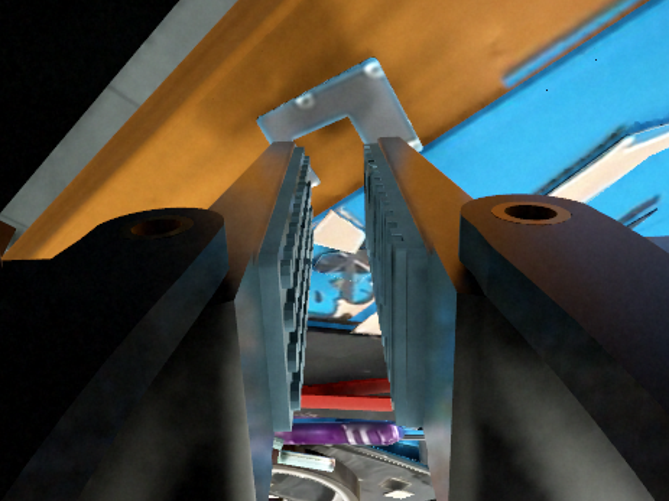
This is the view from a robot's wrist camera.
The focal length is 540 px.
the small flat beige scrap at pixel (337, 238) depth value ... 14.1 cm
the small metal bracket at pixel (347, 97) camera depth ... 11.1 cm
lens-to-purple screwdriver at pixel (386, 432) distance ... 23.2 cm
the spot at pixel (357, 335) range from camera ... 17.5 cm
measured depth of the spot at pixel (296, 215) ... 7.2 cm
